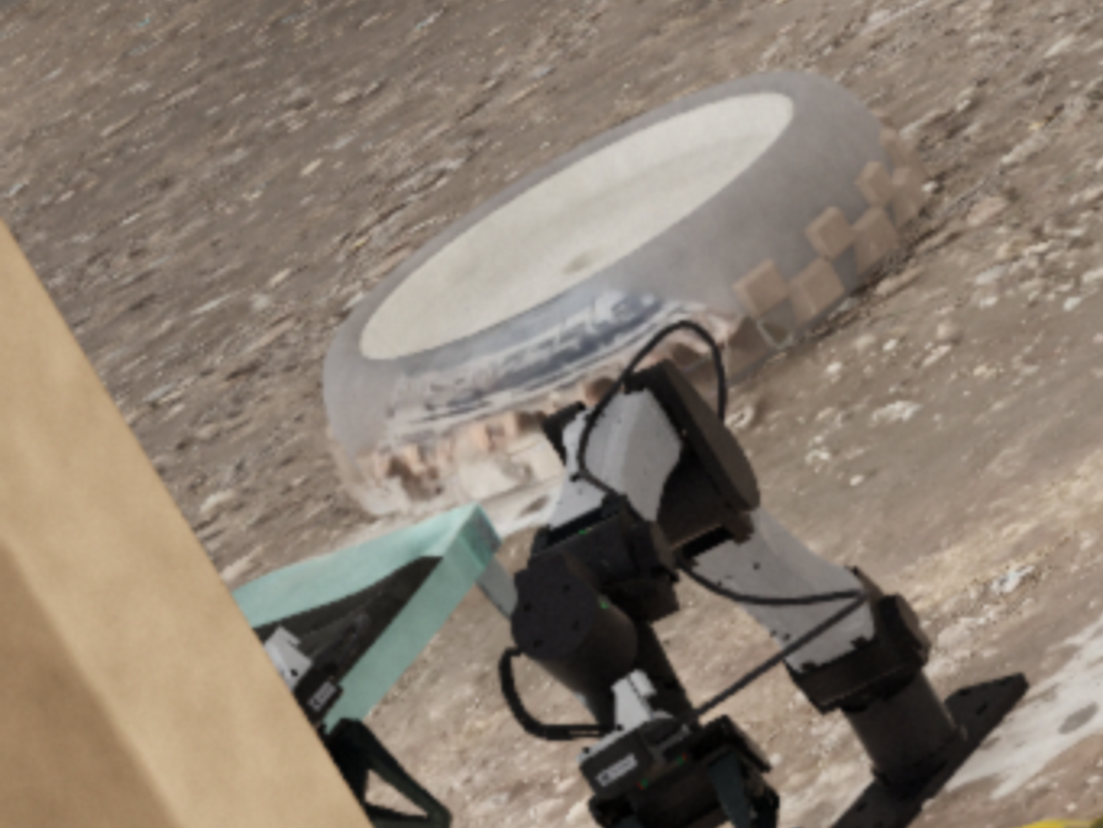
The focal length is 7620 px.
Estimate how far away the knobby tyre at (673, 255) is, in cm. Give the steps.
Physical size: about 54.3 cm
Endpoints: (330, 437), (899, 136)
Apparent size = sqrt((899 - 330)^2 + (437 - 136)^2) = 644 px
Depth = focal length * physical size / apparent size = 7620 * 54.3 / 644 = 642.5 cm
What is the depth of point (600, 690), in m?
4.581
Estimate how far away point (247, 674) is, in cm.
256.9
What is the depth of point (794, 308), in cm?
628.7
